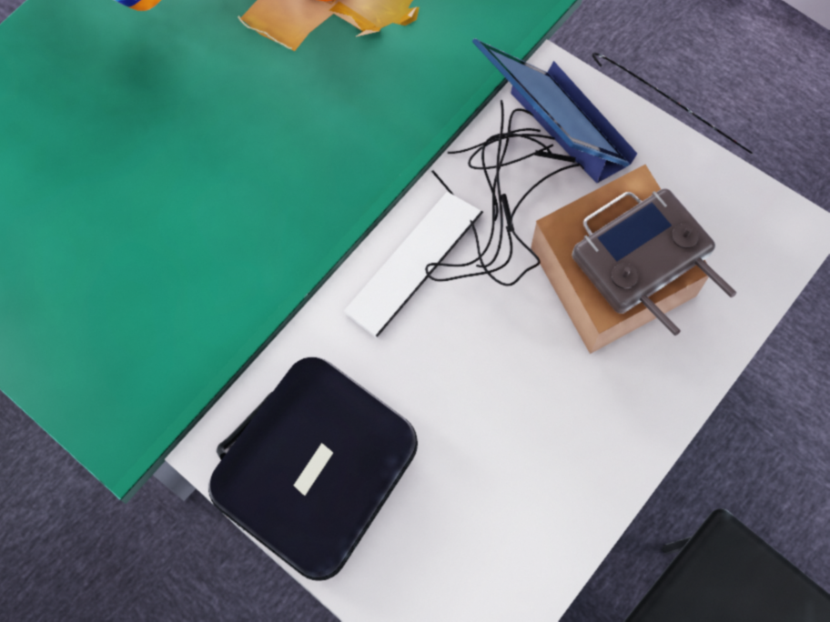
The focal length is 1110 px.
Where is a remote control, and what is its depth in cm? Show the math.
Pixel: (676, 245)
Opposite edges: (605, 299), (699, 225)
Size in the image = √((699 - 605)² + (299 - 225)²) = 120 px
Real size ≈ 18.5 cm
Depth = focal length · real size / size in the image = 1110 · 18.5 / 120 = 171.1 cm
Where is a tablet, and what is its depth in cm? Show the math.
Pixel: (542, 97)
Opposite edges: (534, 118), (572, 81)
Size in the image = √((572 - 534)² + (118 - 81)²) = 53 px
Real size ≈ 9.3 cm
Depth = focal length · real size / size in the image = 1110 · 9.3 / 53 = 194.8 cm
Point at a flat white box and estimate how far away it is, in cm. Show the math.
Pixel: (430, 233)
Opposite edges: (359, 325), (465, 201)
Size in the image = √((465 - 359)² + (325 - 201)²) = 163 px
Real size ≈ 28.0 cm
Depth = focal length · real size / size in the image = 1110 · 28.0 / 163 = 190.7 cm
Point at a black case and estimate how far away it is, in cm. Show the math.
Pixel: (324, 430)
Opposite edges: (256, 539), (367, 390)
Size in the image = √((367 - 256)² + (539 - 390)²) = 186 px
Real size ≈ 27.4 cm
Depth = focal length · real size / size in the image = 1110 · 27.4 / 186 = 163.5 cm
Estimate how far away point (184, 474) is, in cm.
174.4
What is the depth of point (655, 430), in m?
1.73
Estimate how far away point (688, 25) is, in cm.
283.3
